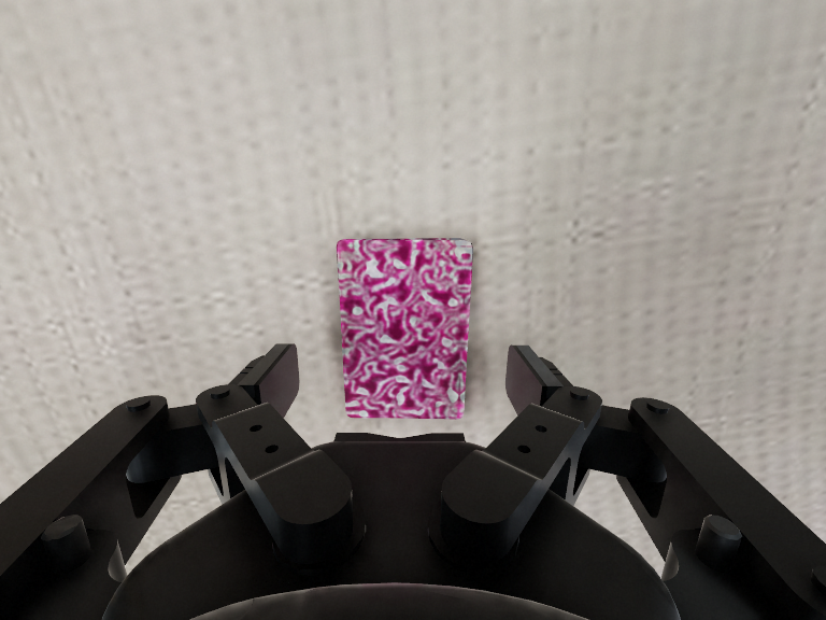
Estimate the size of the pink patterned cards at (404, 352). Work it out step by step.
True span ≈ 8.7 cm
Edges: (404, 240), (404, 418)
Span in pixels = 418 - 240 = 178 px
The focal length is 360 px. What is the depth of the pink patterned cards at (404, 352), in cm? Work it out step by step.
Distance from the camera = focal length × true span / span in pixels = 360 × 8.7 / 178 = 17.6 cm
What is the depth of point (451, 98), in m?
0.145
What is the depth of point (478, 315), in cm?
17.1
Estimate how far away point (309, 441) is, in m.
0.190
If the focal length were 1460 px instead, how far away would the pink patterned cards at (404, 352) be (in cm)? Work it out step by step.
Distance from the camera = focal length × true span / span in pixels = 1460 × 8.7 / 178 = 71.4 cm
